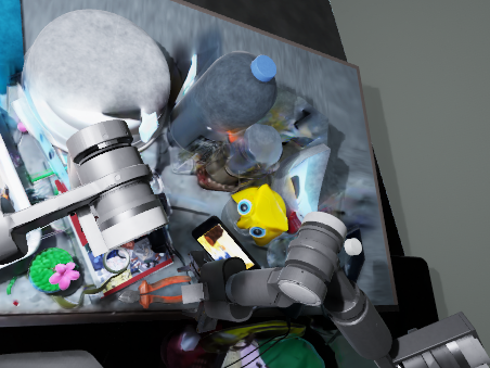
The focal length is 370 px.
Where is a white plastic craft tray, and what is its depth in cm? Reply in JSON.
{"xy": [14, 180], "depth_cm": 64.3}
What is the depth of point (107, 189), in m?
0.297
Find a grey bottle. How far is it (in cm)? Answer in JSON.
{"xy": [228, 78], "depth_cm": 69.9}
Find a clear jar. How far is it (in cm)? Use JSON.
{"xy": [241, 163], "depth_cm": 74.5}
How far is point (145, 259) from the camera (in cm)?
77.2
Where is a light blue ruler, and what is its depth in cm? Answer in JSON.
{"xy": [29, 121], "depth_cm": 73.5}
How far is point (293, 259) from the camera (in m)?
0.440
